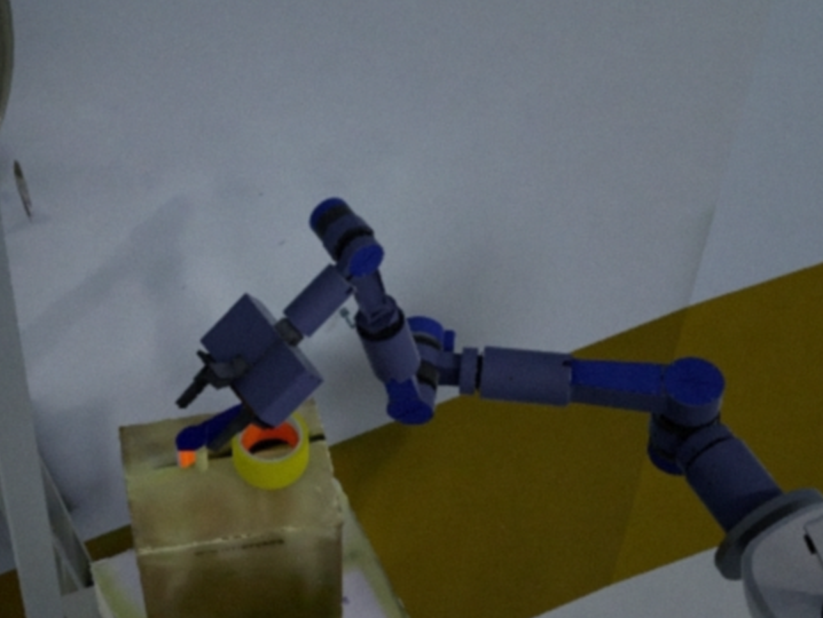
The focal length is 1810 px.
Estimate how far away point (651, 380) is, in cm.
243.4
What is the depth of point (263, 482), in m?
2.248
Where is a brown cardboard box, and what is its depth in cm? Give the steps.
Pixel: (201, 537)
Opposite edges: (133, 546), (342, 515)
Size in pixels = sqrt((342 - 133)^2 + (546 - 515)^2) = 211 px
Physical size: about 26.0 cm
Distance = focal length * physical size / size in pixels = 1810 * 26.0 / 211 = 223.0 cm
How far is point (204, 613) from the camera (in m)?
2.351
